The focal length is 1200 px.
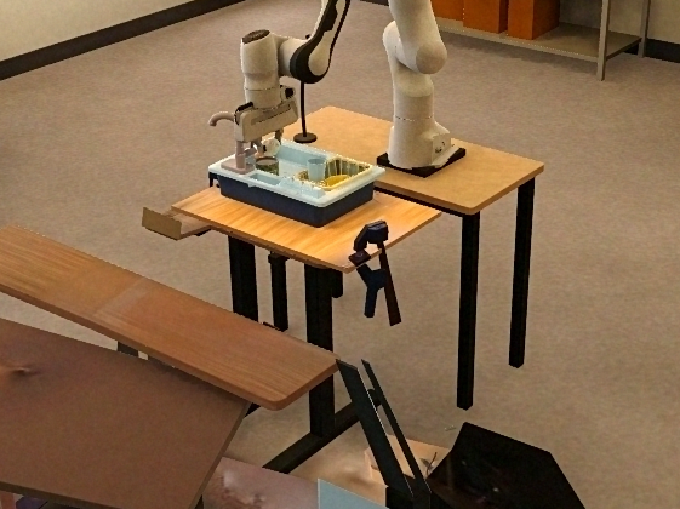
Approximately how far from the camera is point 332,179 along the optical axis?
3126 mm

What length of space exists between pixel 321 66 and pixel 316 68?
0.050 feet

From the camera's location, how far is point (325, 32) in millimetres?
2909

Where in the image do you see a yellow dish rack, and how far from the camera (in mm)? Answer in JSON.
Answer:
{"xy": [327, 189], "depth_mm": 3013}

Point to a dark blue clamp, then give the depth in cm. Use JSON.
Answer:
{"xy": [376, 236], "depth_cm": 285.1}

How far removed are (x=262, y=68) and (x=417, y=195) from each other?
61.1 cm

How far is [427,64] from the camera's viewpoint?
10.395 feet

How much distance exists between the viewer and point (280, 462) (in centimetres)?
321.2

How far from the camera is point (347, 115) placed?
3.792m

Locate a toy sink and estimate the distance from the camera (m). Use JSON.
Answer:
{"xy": [273, 190], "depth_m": 3.047}

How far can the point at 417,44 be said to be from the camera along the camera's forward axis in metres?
3.164

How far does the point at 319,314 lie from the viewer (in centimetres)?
312.8

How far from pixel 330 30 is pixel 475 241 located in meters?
0.736

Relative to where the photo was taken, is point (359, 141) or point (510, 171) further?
point (359, 141)

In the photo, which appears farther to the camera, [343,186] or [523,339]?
[523,339]

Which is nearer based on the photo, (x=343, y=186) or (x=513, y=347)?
(x=343, y=186)

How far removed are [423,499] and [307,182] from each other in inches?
36.03

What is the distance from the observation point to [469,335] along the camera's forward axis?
3.400 meters

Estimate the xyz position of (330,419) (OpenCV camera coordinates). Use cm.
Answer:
(-2.7, 45.5, 331.1)

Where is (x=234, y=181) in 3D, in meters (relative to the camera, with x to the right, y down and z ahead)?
(-0.275, -0.192, 3.140)
